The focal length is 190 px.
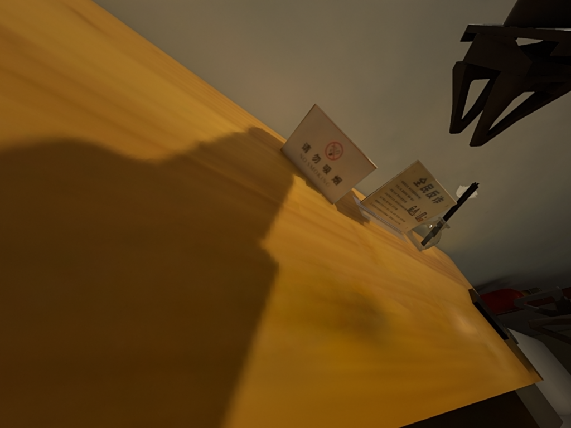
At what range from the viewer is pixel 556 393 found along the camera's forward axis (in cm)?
95.8

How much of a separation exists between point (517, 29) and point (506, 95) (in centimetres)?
4.9

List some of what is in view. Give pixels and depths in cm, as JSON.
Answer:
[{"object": "acrylic sign", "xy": [416, 195], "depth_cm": 30.6}, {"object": "black square slab", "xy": [488, 315], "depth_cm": 39.6}]

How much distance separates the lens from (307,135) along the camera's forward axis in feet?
0.74

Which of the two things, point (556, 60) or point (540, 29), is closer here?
point (540, 29)

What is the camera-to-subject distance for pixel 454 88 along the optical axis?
0.22 metres

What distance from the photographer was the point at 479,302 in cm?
41.2

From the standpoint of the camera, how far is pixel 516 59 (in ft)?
0.52

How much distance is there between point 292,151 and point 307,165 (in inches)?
1.05

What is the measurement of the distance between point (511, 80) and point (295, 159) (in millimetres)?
203

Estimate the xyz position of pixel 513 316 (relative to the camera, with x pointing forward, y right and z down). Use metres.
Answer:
(1.190, 1.448, 0.653)

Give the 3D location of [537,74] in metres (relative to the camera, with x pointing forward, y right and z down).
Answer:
(0.155, 0.208, -0.115)

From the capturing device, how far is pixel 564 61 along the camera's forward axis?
162 millimetres

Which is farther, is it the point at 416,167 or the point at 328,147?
the point at 416,167

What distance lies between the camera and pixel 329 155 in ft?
0.73

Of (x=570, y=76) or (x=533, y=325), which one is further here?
(x=533, y=325)

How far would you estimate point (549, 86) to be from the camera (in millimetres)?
169

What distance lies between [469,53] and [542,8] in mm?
48
